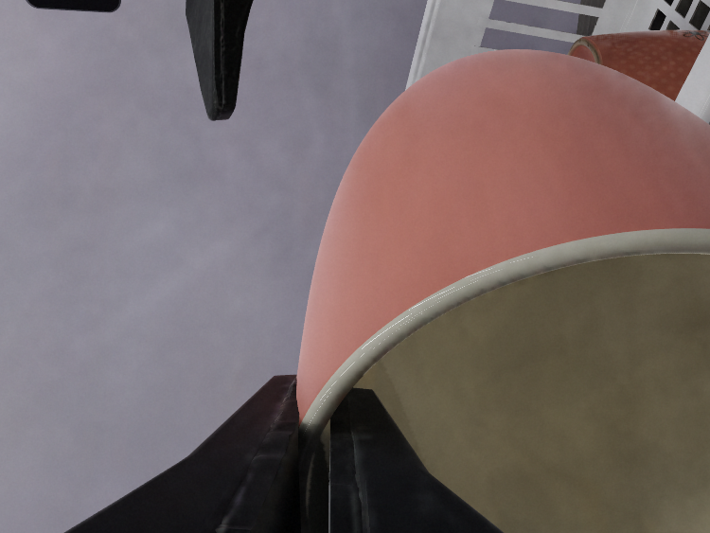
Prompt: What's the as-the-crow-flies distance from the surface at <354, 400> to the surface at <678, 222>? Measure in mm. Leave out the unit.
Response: 47

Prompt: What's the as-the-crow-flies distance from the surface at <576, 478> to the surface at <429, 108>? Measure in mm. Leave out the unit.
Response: 78

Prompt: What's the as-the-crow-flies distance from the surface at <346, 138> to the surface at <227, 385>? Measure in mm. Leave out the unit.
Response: 233

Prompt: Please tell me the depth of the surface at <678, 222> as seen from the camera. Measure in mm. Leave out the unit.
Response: 68

